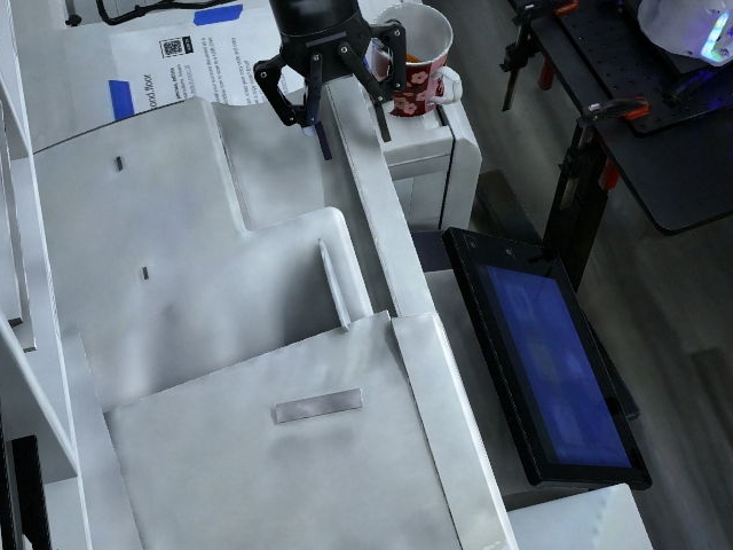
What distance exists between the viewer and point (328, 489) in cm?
83.1

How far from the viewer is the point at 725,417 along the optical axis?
222.8cm

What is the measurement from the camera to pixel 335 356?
2.901 ft

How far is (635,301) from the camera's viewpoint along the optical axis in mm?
2355

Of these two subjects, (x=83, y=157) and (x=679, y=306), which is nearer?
(x=83, y=157)

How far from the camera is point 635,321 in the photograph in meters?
2.332

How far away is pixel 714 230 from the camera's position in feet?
8.036

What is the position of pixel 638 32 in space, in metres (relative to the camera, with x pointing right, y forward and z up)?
(0.408, 1.715, 0.363)

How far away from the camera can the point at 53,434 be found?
613 mm

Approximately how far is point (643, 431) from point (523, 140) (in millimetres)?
722

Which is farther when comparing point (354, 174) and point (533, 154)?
point (533, 154)

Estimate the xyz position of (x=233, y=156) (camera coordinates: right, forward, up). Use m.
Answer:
(-0.129, 1.097, 0.114)

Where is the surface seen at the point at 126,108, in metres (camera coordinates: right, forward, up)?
(-0.277, 1.315, 0.193)

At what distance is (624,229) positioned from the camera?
8.023 ft

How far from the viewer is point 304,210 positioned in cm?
107.9

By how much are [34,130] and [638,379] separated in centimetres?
138.6

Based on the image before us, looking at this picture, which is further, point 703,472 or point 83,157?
point 703,472

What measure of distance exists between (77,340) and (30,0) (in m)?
0.629

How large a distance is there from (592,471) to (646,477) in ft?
0.269

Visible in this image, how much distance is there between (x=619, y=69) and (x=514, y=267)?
1.934ft

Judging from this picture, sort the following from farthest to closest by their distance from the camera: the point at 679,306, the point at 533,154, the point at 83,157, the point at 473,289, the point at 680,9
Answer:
the point at 533,154 → the point at 679,306 → the point at 680,9 → the point at 473,289 → the point at 83,157

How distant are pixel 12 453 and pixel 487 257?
0.677 metres

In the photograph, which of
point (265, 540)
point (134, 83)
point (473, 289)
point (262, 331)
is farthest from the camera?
point (134, 83)
